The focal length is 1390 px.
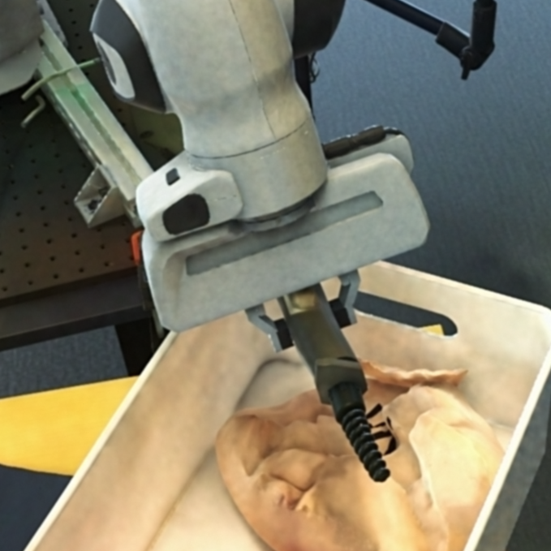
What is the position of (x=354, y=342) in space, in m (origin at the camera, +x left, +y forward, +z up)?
(-0.069, 1.221, -0.059)

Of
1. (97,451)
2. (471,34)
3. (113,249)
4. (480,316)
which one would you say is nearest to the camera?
(97,451)

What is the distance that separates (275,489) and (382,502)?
0.09 meters

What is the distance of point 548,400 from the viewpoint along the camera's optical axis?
111.7 cm

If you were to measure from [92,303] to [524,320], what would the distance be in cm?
46.2

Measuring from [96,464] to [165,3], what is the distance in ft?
1.18

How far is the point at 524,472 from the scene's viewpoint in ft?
3.62

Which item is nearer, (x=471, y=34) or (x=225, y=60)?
(x=225, y=60)

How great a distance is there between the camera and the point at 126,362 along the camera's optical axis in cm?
158.4

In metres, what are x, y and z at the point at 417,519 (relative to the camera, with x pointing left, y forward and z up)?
(-0.113, 1.099, -0.195)

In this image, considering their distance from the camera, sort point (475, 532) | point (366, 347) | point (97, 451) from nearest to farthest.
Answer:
point (475, 532) → point (97, 451) → point (366, 347)

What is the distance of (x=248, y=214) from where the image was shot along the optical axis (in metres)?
0.92

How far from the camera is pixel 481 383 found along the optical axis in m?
1.18

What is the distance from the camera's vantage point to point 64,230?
4.668 ft

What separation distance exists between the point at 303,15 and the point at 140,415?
336 millimetres

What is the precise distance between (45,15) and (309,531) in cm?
82.5

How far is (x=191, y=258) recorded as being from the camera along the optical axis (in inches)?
37.40

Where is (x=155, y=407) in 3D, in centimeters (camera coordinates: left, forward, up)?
(9.5, 110.5, -10.5)

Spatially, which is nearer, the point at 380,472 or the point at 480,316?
the point at 380,472

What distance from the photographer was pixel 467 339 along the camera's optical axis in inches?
45.31

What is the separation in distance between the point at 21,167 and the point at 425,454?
622mm

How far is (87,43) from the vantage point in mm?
1633
